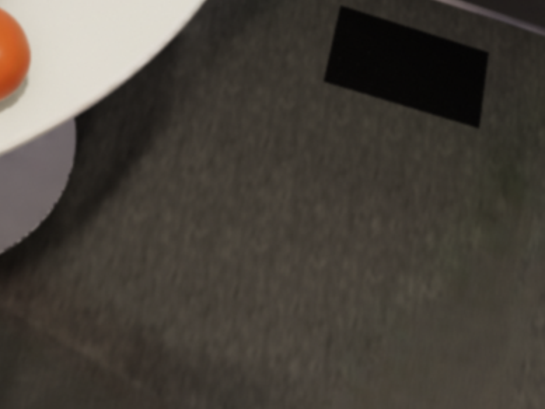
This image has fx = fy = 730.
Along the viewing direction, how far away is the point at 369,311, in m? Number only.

1.74

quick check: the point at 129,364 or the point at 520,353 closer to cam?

point at 129,364

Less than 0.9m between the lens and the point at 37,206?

no

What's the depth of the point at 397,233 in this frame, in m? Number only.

1.81

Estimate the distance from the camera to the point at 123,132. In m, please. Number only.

1.68

